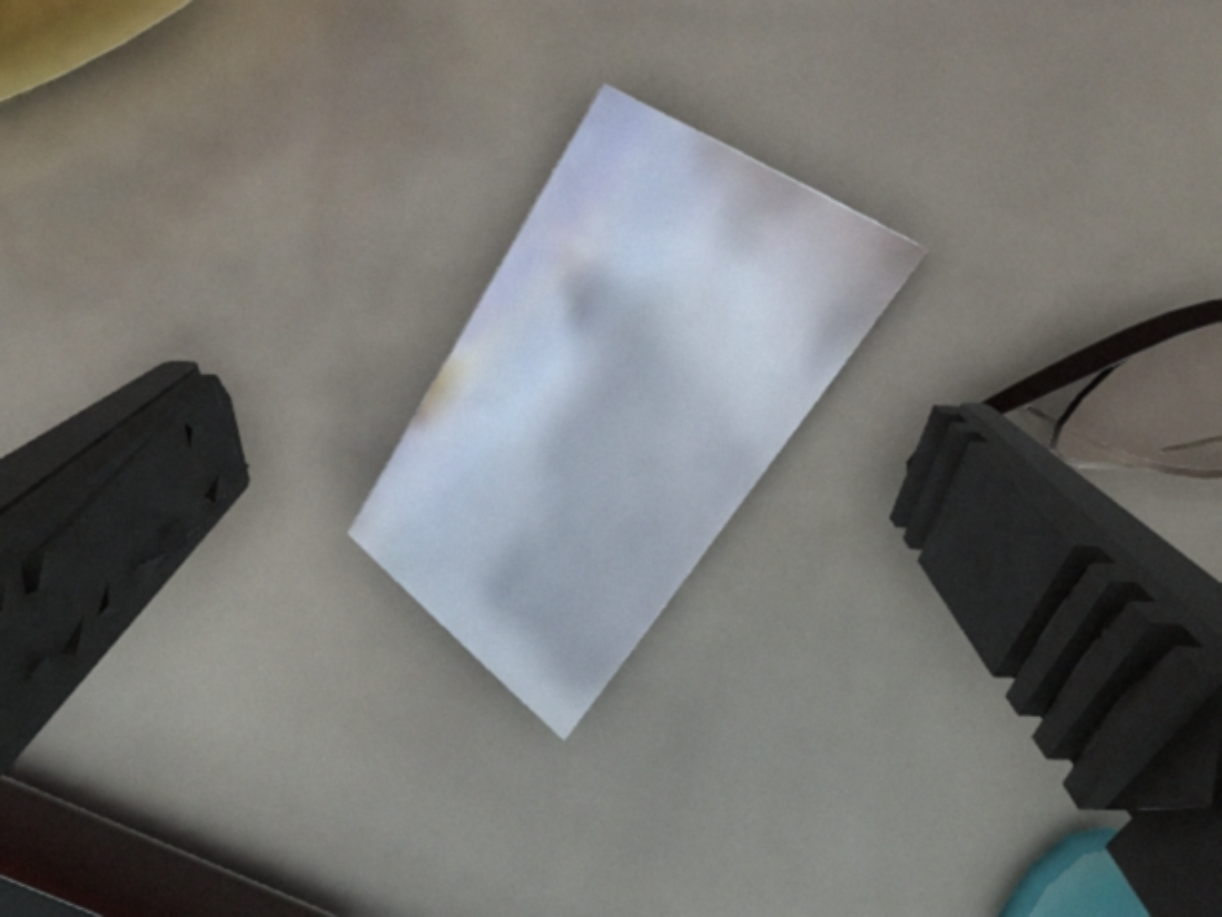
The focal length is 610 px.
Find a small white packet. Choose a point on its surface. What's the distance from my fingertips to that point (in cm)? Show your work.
Where the fingertips would meet: pixel (587, 447), depth ≈ 7.1 cm
Small white packet: pixel (722, 321), depth ≈ 8.0 cm
Forward = object depth - fingertip depth = 8.0 - 7.1 = 0.9 cm
Right of the fingertips ≈ 1.7 cm
Down from the fingertips ≈ -1.7 cm
Total distance = sqrt(forward^2 + right^2 + down^2) = sqrt(0.9^2 + 1.7^2 + (-1.7)^2) = 2.6 cm
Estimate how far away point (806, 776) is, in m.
0.098
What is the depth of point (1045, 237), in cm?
8.6
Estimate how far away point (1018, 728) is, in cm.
9.8
